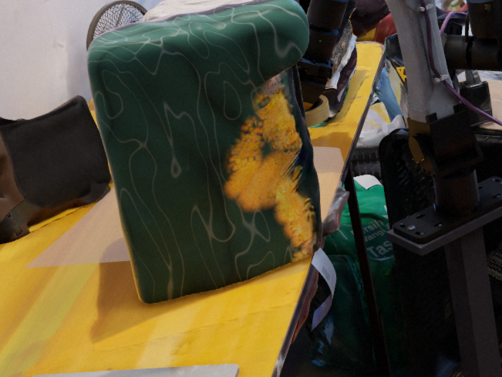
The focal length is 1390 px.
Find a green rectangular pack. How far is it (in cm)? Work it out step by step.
Position in the image: (247, 163)
Edges: (192, 10), (233, 284)
Size in the image = √((233 − 192)² + (284 − 10)²) = 277 px
True size ≈ 38.3 cm
Depth = focal length × true size / size in the image = 1390 × 38.3 / 277 = 192.2 cm
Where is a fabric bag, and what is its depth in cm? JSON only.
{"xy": [64, 140], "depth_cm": 223.6}
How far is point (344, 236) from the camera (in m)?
2.936
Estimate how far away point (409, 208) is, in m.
2.808
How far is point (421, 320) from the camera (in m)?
2.871
